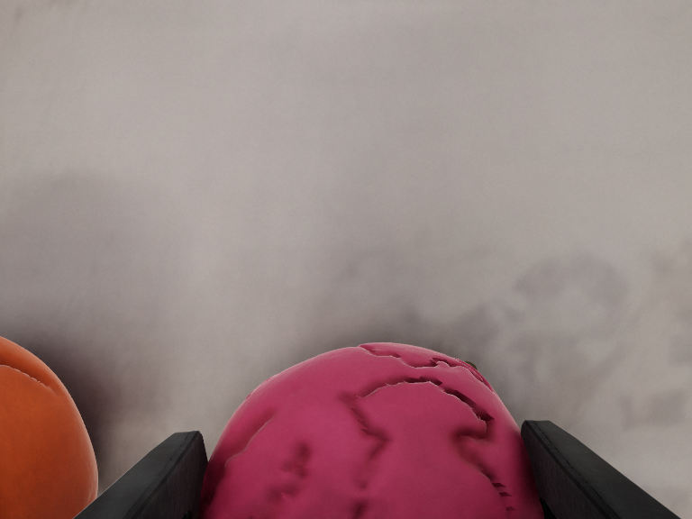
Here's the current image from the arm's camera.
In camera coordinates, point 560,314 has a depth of 134 mm.
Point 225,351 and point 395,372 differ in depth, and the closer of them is point 395,372.
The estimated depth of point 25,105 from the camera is 165 mm.
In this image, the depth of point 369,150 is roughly 148 mm.
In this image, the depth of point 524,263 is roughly 138 mm.
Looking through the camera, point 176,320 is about 148 mm away.
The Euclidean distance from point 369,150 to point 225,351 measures 63 mm.
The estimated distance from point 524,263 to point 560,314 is 14 mm.
